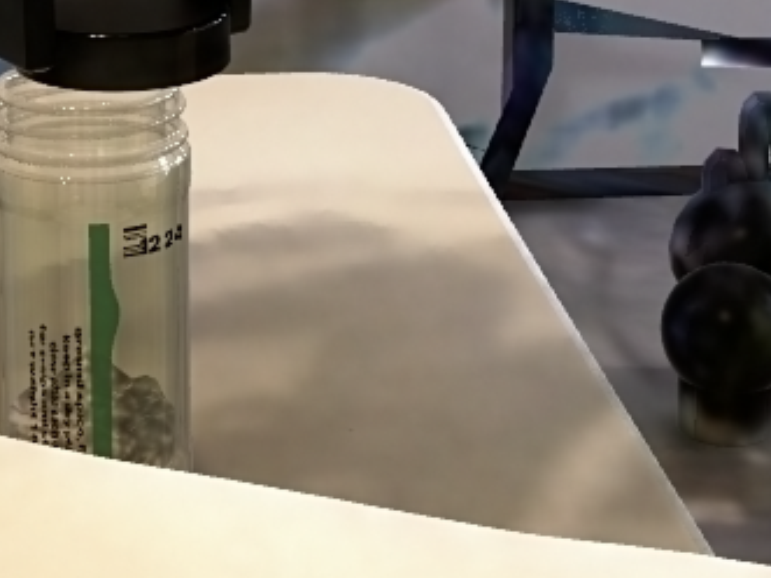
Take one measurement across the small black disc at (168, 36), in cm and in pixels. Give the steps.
Physical size ~ 4.1 cm
Edge pixels: (56, 36), (230, 36)
Size in the image = 230 - 56 = 174 px
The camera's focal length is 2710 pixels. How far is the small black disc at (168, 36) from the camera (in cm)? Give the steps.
Distance = focal length * physical size / size in the image = 2710 * 4.1 / 174 = 63.9 cm
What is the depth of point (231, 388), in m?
0.71
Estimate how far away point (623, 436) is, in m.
0.69
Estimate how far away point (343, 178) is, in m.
0.89
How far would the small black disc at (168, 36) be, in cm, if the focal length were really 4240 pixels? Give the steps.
Distance = focal length * physical size / size in the image = 4240 * 4.1 / 174 = 99.9 cm
